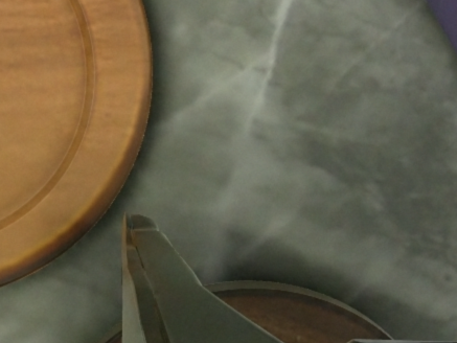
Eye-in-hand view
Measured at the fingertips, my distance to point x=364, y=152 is 8.1 cm.
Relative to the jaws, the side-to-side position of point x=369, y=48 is 6.3 cm to the right.
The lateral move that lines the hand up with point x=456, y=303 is 8.4 cm to the right.
